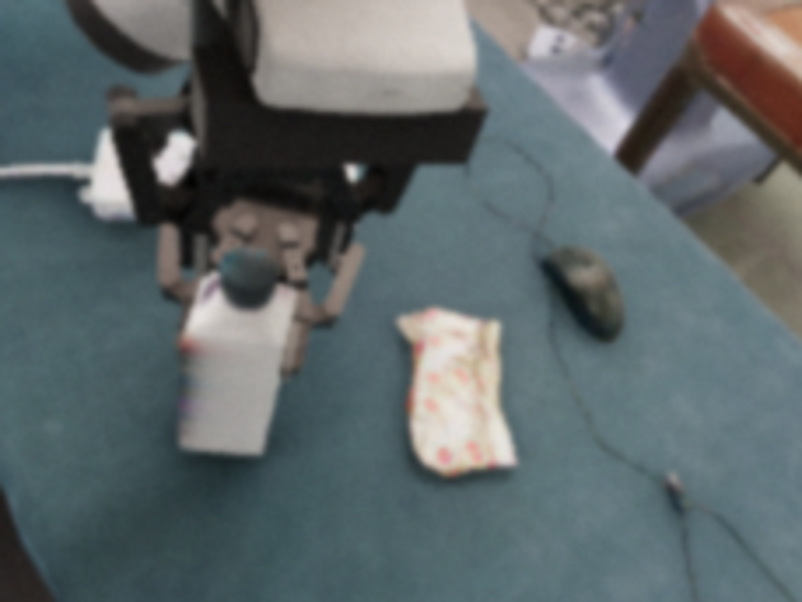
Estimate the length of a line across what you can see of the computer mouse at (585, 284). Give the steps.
Real span ≈ 11.3 cm
Edges: (561, 245), (618, 335)
Span in pixels = √((618 - 561)² + (335 - 245)²) = 107 px
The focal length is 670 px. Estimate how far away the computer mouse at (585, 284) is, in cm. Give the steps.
Distance from the camera = focal length × real span / span in pixels = 670 × 11.3 / 107 = 70.8 cm
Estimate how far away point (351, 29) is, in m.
0.18
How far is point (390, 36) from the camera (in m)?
0.19
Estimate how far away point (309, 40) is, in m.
0.18
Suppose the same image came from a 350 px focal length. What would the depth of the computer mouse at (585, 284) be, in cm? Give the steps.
Distance from the camera = focal length × real span / span in pixels = 350 × 11.3 / 107 = 37.0 cm
